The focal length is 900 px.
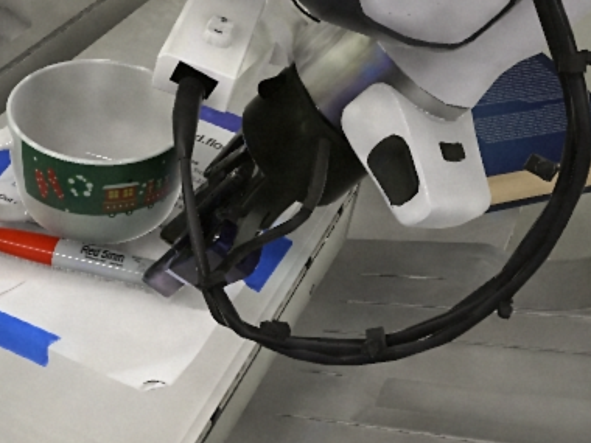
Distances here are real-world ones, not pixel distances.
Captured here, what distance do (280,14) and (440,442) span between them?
29.7cm

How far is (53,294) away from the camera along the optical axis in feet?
1.888

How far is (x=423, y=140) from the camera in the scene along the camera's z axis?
0.432 meters

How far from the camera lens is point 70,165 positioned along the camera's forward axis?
54.1 cm

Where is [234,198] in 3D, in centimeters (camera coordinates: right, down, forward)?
(-3.5, -1.3, 50.9)

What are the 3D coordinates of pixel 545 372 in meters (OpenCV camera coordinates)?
(0.171, 0.104, 0.632)

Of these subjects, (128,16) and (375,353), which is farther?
(128,16)

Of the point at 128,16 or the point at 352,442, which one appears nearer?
the point at 352,442

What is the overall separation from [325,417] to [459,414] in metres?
0.091

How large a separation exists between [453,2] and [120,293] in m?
0.319

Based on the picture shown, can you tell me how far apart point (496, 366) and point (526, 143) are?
0.599 feet

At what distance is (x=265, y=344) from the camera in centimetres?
35.0

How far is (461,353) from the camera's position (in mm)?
662

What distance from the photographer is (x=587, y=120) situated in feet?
0.944

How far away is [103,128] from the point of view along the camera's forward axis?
65.9 centimetres

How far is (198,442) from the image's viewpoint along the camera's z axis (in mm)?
542
